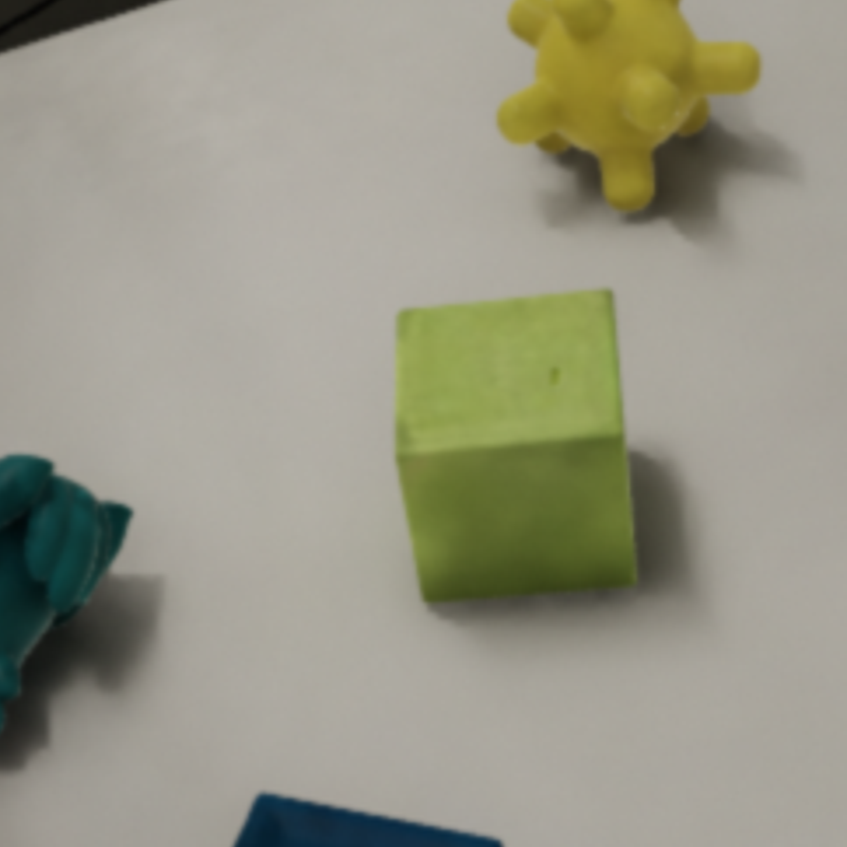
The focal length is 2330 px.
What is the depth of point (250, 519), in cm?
62.2
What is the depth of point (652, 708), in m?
0.556
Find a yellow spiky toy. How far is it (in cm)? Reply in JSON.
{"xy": [603, 96], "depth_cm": 65.7}
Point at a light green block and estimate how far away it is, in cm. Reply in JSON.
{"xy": [470, 421], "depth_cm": 55.5}
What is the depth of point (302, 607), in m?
0.597
